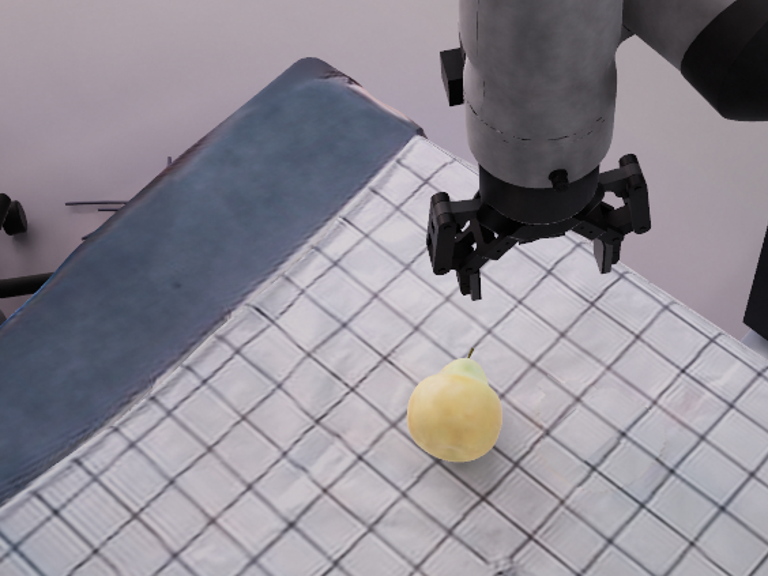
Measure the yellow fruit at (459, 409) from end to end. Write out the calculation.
True size ≈ 7.3 cm
Opposite edges: (411, 435), (495, 392)
Size in pixels = sqrt((495 - 411)^2 + (435 - 392)^2) = 94 px
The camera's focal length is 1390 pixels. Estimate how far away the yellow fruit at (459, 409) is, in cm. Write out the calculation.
Depth = focal length * true size / size in pixels = 1390 * 7.3 / 94 = 107.9 cm
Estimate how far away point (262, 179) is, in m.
1.266
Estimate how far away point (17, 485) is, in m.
1.112
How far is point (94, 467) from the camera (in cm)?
111.4
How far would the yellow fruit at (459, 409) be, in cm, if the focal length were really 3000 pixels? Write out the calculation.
Depth = focal length * true size / size in pixels = 3000 * 7.3 / 94 = 233.0 cm
